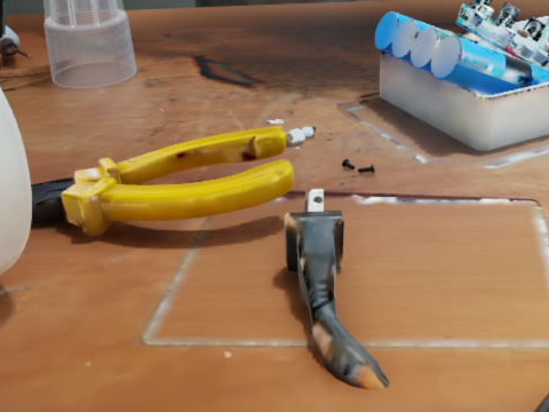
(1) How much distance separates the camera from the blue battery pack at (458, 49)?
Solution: It's roughly 30.8 cm from the lens.
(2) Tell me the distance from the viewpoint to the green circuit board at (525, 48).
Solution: Maybe 37.0 cm.
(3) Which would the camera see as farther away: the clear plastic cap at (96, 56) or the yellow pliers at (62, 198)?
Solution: I'd go with the clear plastic cap.
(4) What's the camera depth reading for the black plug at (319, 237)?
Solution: Estimated at 23.1 cm.
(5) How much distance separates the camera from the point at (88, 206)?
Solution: Roughly 26.6 cm.
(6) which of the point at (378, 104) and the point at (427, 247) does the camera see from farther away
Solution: That would be the point at (378, 104).
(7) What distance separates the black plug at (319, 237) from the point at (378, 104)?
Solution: It comes to 16.5 cm.
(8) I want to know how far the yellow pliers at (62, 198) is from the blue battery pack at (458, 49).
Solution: Somewhere around 16.9 cm.
